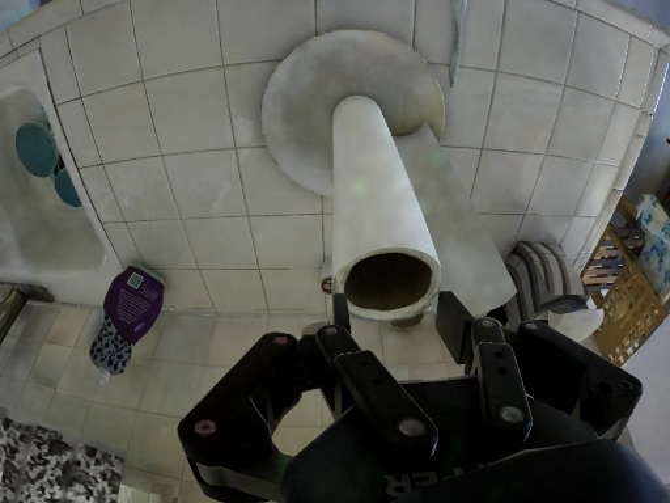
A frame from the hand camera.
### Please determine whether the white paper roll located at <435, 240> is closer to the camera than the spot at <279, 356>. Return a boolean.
False

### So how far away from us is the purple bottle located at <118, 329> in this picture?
~45.2 cm

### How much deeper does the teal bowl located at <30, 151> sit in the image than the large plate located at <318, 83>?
~20.0 cm

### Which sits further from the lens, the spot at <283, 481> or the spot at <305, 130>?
The spot at <305, 130>

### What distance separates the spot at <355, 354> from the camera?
~9.5 cm

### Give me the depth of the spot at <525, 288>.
~49.1 cm

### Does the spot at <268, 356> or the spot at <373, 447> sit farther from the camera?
The spot at <268, 356>

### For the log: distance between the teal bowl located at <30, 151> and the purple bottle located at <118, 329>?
~55.4 cm

